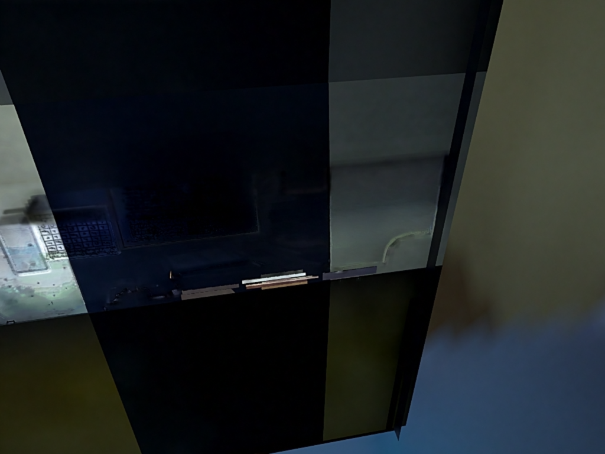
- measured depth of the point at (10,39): 0.76 m
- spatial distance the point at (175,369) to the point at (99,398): 0.22 m
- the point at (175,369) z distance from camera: 1.29 m
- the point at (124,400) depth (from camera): 1.32 m
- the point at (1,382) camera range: 1.19 m
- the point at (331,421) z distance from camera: 1.58 m
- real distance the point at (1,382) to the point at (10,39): 0.85 m
